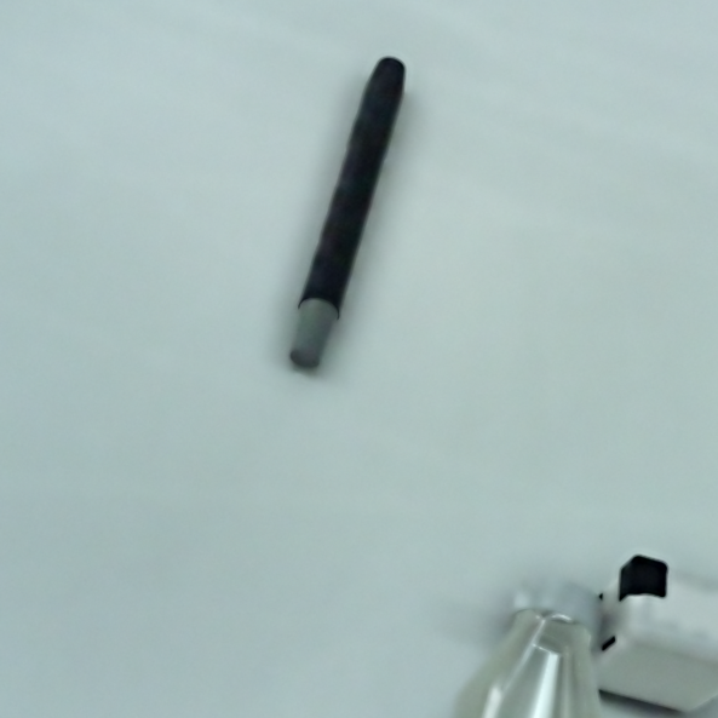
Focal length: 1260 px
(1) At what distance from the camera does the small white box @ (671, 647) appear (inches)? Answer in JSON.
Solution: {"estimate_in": 12.2}
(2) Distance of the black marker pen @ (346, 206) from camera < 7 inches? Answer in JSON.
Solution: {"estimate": false}
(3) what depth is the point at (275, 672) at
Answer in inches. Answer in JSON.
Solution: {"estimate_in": 12.7}
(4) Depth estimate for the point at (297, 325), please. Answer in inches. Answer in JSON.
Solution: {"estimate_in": 14.5}
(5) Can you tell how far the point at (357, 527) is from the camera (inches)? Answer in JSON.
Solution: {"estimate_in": 13.8}
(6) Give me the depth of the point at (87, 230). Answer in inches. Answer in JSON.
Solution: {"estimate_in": 14.9}
